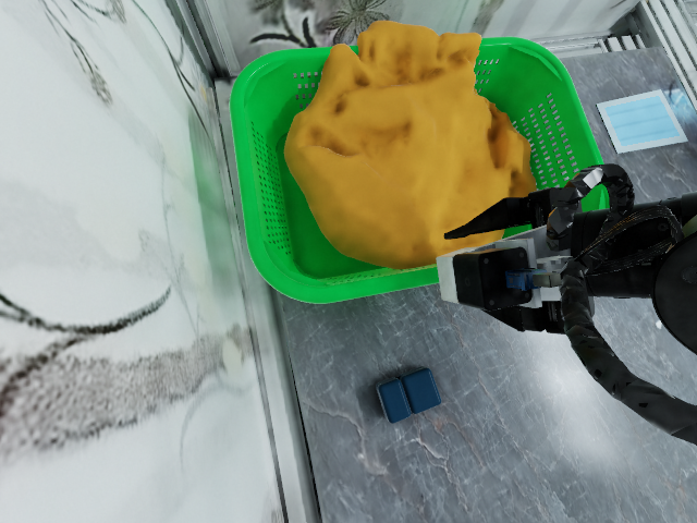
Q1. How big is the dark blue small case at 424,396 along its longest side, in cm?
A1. 6.4 cm

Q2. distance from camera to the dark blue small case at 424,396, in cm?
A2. 32.9 cm

